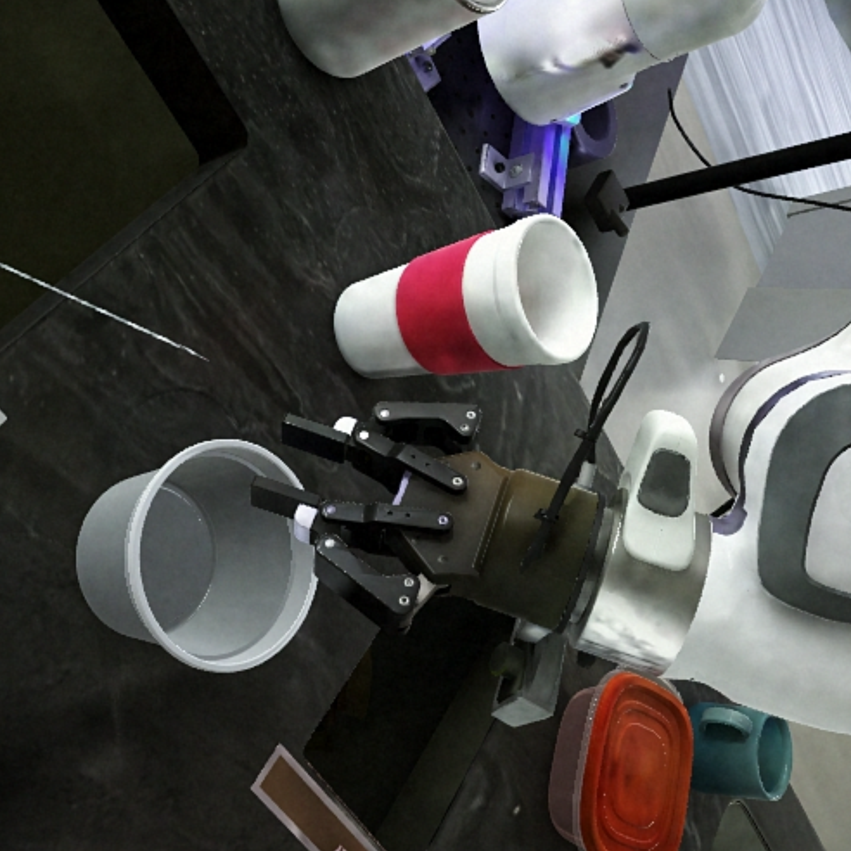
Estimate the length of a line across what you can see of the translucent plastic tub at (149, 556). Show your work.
Physical span ≈ 11.3 cm
Edges: (157, 470), (254, 665)
Span in pixels = √((254 − 157)² + (665 − 470)²) = 218 px
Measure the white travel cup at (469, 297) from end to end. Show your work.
Physical span ≈ 17.5 cm
Edges: (334, 313), (596, 284)
Span in pixels = √((596 − 334)² + (313 − 284)²) = 264 px
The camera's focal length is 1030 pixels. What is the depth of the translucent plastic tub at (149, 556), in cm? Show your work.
Depth = focal length × physical span / span in pixels = 1030 × 11.3 / 218 = 53.4 cm
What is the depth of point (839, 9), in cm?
79.8
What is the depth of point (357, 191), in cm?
72.1
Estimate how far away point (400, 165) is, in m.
0.76
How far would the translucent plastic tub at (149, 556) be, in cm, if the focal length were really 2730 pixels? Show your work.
Depth = focal length × physical span / span in pixels = 2730 × 11.3 / 218 = 141.5 cm
